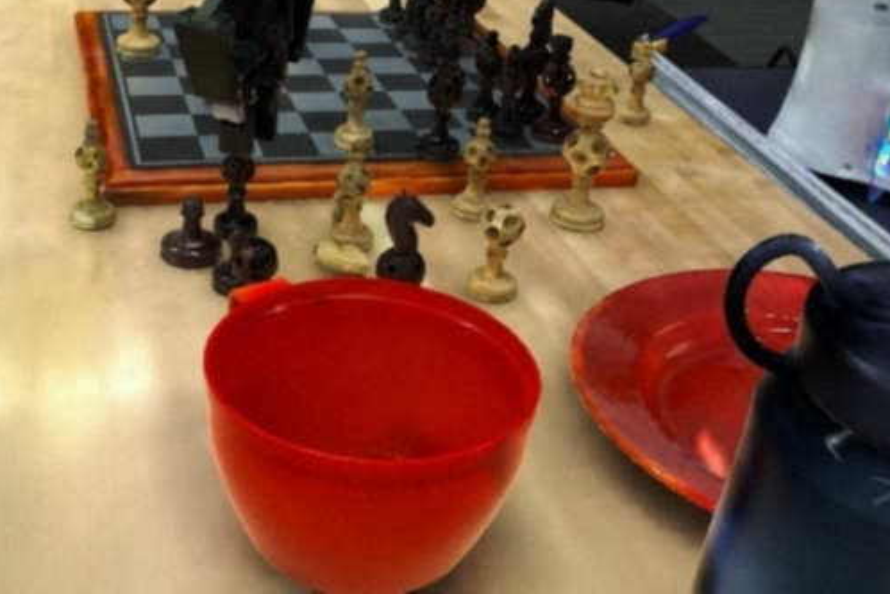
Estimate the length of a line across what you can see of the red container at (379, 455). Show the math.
Real span ~ 12.4 cm
Opposite edges: (209, 435), (528, 435)
Span in pixels = 528 - 209 = 319 px
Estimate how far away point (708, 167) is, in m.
0.940
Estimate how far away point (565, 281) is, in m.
0.754
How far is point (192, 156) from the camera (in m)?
0.832
